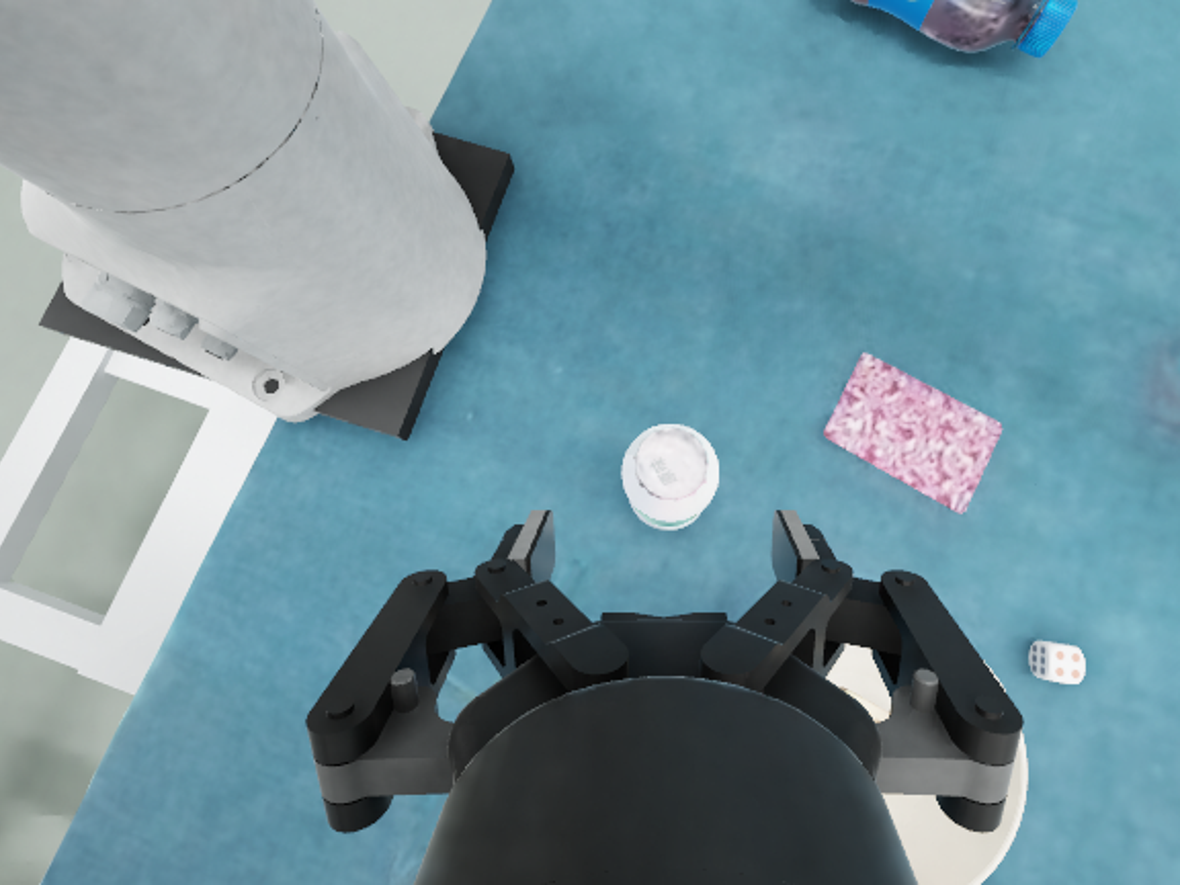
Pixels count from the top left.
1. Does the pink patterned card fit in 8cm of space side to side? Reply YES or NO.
YES.
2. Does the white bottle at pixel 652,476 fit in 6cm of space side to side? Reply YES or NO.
YES.
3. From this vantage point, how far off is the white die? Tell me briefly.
30.1cm, roughly.
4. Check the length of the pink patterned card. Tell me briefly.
Somewhere around 8.4cm.
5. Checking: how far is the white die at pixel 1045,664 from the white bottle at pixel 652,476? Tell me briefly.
~22.8cm
